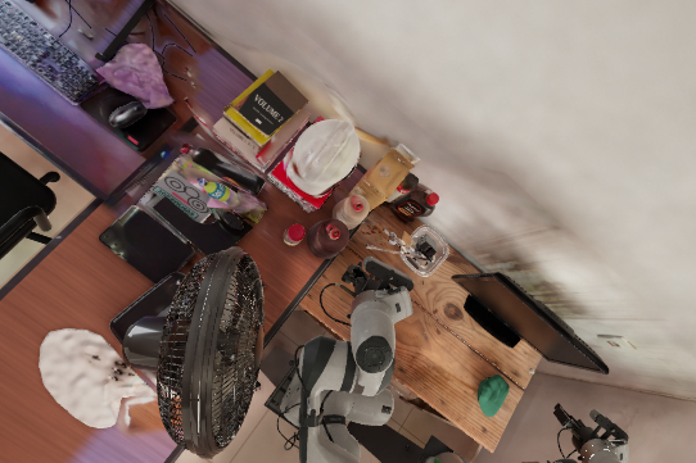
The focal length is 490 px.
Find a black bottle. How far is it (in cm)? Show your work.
Pixel: (211, 162)
Edges: (188, 149), (261, 189)
Span in pixels = sqrt((261 - 188)^2 + (189 - 149)^2) = 83 px
Physical span ≈ 27.3 cm
Distance = focal length * physical span / span in pixels = 490 * 27.3 / 83 = 161.2 cm
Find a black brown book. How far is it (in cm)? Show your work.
Pixel: (274, 90)
Edges: (256, 88), (286, 122)
Span in pixels = sqrt((286 - 256)^2 + (122 - 88)^2) = 45 px
Physical span ≈ 15.1 cm
Distance = focal length * physical span / span in pixels = 490 * 15.1 / 45 = 164.4 cm
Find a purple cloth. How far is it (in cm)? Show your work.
Pixel: (138, 75)
Edges: (116, 52), (164, 107)
Span in pixels = sqrt((164 - 116)^2 + (107 - 52)^2) = 73 px
Physical span ≈ 24.0 cm
Distance = focal length * physical span / span in pixels = 490 * 24.0 / 73 = 161.1 cm
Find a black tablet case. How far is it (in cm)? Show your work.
Pixel: (132, 244)
Edges: (114, 220), (179, 270)
Span in pixels = sqrt((179 - 114)^2 + (270 - 220)^2) = 82 px
Physical span ≈ 25.4 cm
Distance = focal length * physical span / span in pixels = 490 * 25.4 / 82 = 151.8 cm
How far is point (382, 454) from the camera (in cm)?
203.9
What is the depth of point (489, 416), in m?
1.902
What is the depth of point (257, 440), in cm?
239.6
